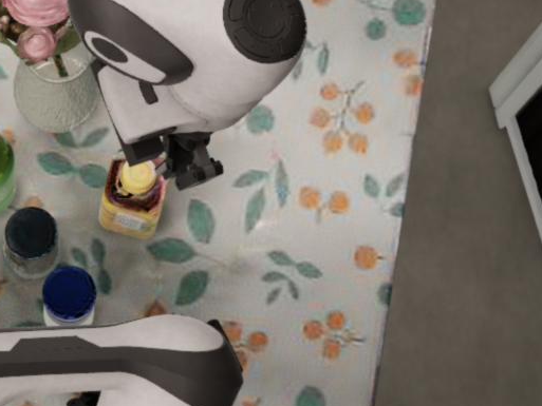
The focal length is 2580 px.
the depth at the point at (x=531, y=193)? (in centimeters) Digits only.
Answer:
325
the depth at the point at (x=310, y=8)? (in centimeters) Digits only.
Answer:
258
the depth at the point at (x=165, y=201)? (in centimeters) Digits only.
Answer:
253
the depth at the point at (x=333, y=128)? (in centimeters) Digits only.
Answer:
256
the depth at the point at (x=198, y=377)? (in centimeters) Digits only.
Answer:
191
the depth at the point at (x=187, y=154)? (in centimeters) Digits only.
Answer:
221
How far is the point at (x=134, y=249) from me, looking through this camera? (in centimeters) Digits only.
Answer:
252
